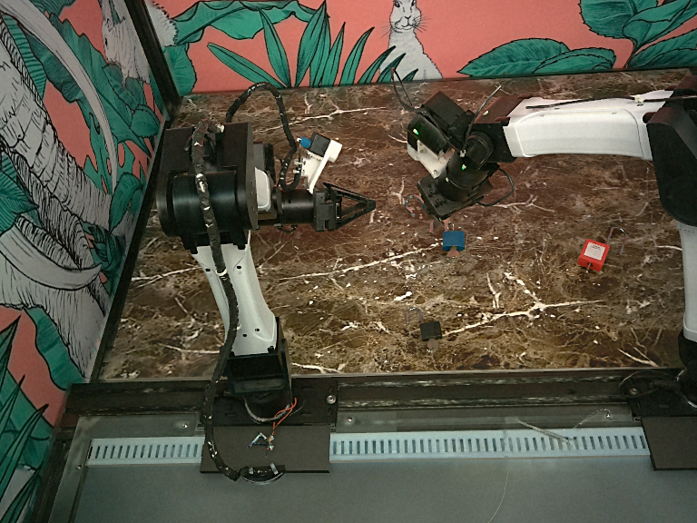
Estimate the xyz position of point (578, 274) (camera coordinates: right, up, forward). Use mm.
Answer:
(378, -22, 1011)

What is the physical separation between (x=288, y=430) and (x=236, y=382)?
108 mm

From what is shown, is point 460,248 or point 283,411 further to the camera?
point 460,248

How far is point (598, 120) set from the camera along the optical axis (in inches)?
25.85

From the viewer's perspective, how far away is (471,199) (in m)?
0.927

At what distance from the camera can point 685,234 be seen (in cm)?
67.2

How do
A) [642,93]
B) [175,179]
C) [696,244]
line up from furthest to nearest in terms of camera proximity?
[642,93] → [696,244] → [175,179]

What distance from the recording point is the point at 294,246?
1.092 m

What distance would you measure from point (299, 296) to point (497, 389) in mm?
349

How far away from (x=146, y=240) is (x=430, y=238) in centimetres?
51.6

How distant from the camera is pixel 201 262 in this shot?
66.7 cm

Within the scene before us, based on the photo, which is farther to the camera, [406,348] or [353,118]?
[353,118]

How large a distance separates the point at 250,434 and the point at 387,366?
224 mm

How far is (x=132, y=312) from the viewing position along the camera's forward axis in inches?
40.57

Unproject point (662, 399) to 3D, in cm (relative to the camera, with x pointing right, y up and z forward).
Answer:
(43.6, -19.3, 85.7)

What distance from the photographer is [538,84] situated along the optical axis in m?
1.315

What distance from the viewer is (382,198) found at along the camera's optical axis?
1.147 meters
